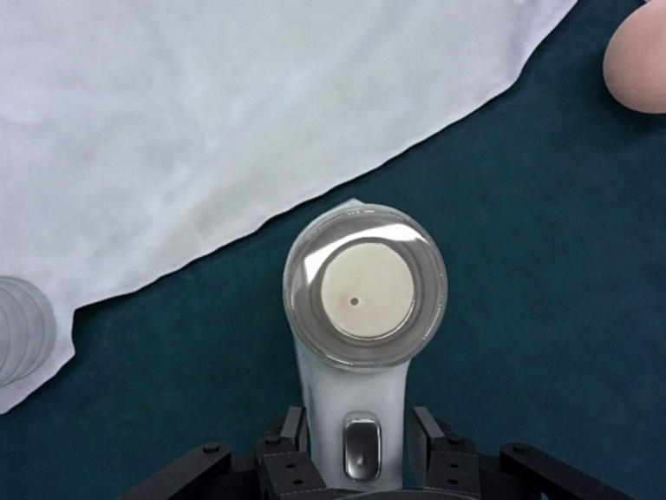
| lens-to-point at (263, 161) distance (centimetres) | 28.3 |
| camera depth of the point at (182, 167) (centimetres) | 28.8 |
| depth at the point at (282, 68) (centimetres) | 29.0 |
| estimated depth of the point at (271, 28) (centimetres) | 29.1 |
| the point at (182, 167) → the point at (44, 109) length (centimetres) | 10.0 |
